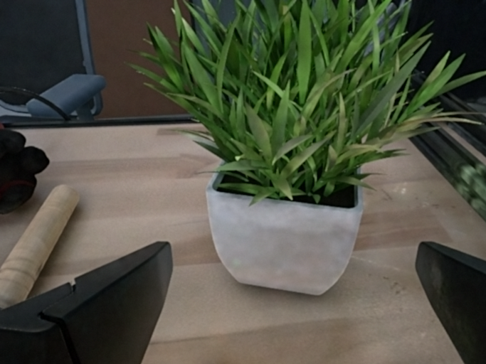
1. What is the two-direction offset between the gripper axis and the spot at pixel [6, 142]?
Left 6.8 in, then up 0.7 in
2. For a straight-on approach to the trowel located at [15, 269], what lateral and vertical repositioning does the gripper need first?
Left 5.4 in, then down 1.3 in
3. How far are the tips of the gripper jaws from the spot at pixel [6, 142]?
8.3 in
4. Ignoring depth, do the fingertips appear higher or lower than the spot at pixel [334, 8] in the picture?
Lower
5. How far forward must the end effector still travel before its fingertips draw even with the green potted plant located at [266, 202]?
1.1 in
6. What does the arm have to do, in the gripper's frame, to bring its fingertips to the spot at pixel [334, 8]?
Right 0.6 in, then up 3.2 in, then forward 1.8 in
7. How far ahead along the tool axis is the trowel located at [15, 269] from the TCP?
2.0 in
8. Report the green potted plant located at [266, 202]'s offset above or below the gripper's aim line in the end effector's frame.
Up 0.4 in
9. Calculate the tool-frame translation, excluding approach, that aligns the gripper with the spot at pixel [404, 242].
Right 3.1 in, then down 1.6 in
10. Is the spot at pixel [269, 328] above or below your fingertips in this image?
Below
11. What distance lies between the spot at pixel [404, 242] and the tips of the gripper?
5.0 in
